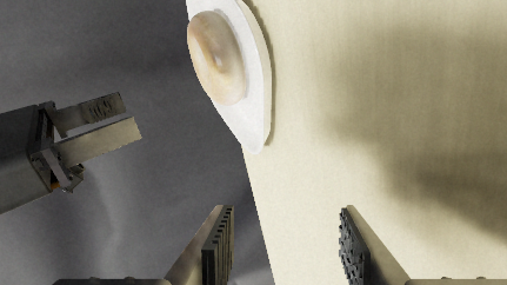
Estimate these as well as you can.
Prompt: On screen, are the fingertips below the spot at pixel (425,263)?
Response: Nope.

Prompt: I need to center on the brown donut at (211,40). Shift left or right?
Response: Easy: left.

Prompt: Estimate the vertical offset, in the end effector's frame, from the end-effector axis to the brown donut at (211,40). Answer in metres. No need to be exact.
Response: For the arm to point straight at the brown donut at (211,40), its up/down shift in the tool frame is 0.10 m up.

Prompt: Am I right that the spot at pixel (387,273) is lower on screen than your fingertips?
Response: Yep.

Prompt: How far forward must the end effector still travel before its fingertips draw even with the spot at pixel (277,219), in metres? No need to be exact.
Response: The spot at pixel (277,219): 0.21 m.

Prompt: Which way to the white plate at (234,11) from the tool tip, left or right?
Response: Confirmed: left.

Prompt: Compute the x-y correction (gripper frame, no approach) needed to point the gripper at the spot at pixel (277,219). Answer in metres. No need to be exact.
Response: The sideways and vertical offset from the gripper's axis to the spot at pixel (277,219) is 0.01 m to the left and 0.08 m down.

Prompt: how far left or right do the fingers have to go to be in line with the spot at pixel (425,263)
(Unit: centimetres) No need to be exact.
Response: For the spot at pixel (425,263): 7 cm to the right.

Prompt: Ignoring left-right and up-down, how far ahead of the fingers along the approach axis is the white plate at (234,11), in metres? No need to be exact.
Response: About 0.12 m, forward only.

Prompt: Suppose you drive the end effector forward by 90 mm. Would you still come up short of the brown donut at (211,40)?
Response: Yep

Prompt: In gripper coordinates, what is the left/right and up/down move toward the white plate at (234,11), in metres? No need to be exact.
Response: The alignment correction needed for the white plate at (234,11) in the gripper's frame is 0.04 m to the left and 0.12 m up.

